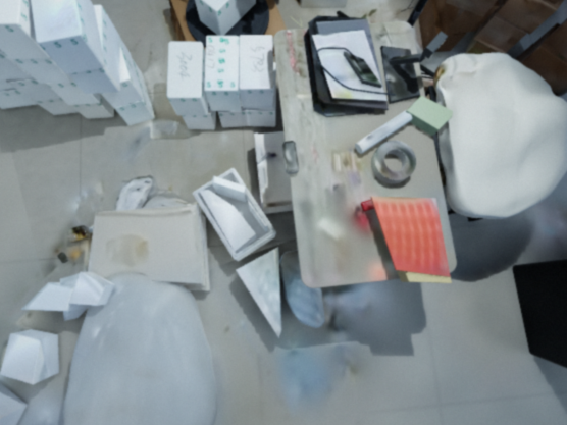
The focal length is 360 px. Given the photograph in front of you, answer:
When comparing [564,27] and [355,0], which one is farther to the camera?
[355,0]

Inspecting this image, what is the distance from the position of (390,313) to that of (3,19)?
183.0cm

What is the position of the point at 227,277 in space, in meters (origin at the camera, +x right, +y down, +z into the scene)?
(-0.262, 0.308, 1.680)

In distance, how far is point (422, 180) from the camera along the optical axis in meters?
1.32

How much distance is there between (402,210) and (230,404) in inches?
44.51

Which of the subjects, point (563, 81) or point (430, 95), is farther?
point (563, 81)

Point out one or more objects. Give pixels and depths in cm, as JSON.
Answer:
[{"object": "white rectangular box", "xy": [222, 209], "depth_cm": 156.3}, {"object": "stacked box", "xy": [111, 72], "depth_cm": 136.6}]

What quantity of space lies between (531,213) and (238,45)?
5.344ft

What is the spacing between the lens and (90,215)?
170.0 centimetres

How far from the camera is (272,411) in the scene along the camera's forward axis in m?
1.59

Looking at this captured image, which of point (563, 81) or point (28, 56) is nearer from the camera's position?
point (28, 56)

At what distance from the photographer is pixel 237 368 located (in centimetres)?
161.0

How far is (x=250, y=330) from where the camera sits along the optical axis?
5.389 ft

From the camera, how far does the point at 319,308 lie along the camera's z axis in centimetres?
154.1

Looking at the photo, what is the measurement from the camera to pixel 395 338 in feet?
5.47

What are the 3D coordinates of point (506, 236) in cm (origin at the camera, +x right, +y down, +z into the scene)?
(110.1, 12.1, 178.3)

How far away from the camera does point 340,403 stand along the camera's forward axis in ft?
5.27

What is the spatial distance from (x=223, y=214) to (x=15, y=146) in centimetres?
112.1
